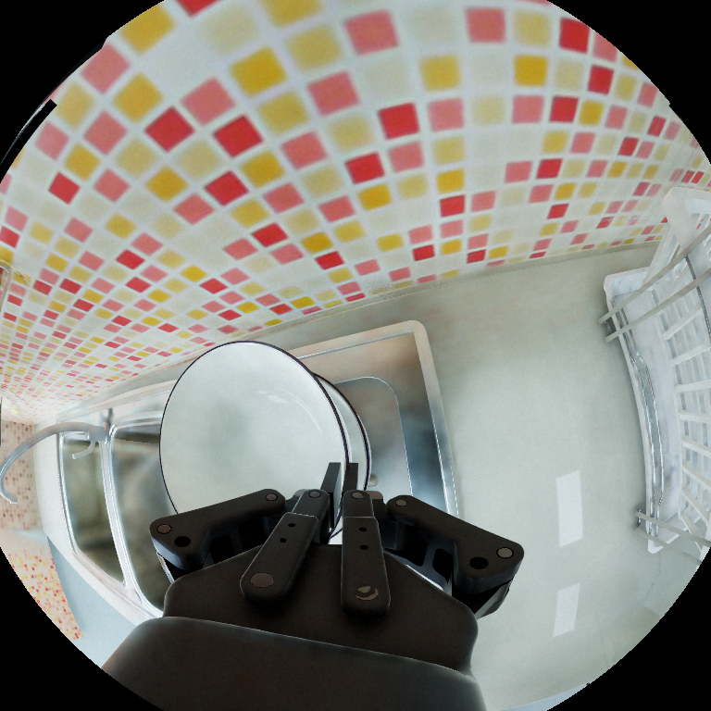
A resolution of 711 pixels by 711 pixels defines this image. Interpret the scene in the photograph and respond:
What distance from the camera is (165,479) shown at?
164 mm

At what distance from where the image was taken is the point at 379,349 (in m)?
0.28

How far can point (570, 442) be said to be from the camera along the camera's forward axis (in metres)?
0.20

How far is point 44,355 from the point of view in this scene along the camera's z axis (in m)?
0.22

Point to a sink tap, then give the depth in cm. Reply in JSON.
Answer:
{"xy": [97, 432], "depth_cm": 37.4}

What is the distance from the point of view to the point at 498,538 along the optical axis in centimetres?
7.0

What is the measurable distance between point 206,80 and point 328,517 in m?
0.20

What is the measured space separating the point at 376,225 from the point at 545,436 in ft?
0.78

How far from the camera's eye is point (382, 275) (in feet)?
0.81

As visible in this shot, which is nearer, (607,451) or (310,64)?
(310,64)

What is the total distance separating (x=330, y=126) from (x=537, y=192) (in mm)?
153

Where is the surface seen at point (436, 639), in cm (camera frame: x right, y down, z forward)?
(1.8, 6.4, 3.7)

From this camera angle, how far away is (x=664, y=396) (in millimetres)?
166

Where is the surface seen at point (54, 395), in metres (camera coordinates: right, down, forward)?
(-0.729, 0.097, 0.382)

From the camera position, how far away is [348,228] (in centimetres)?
17.9

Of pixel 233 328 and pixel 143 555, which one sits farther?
pixel 143 555

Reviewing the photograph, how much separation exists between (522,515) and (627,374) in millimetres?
184

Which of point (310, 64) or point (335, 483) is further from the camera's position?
point (335, 483)
